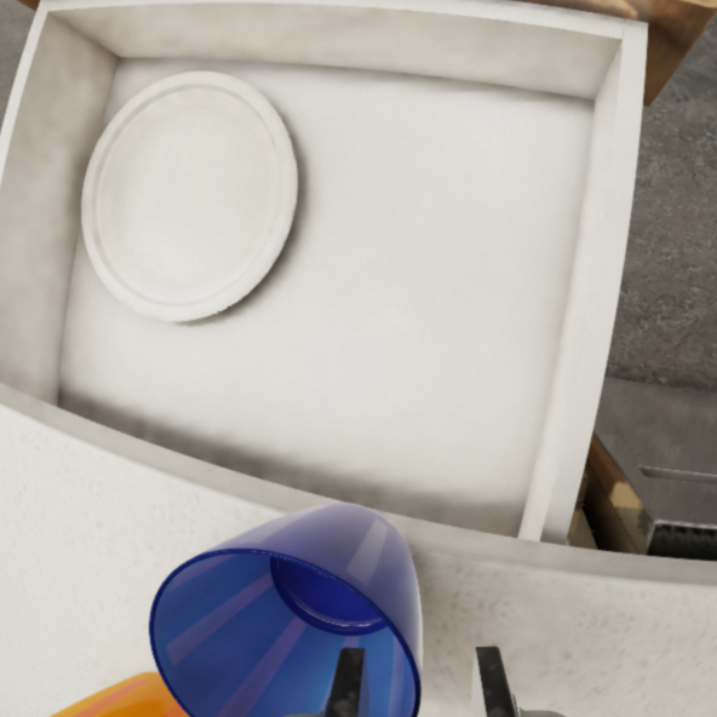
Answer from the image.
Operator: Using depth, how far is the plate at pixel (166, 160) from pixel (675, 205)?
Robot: 925 millimeters
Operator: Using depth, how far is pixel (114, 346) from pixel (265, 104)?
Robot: 213 millimeters
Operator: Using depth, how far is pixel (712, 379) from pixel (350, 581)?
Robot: 1059 millimeters
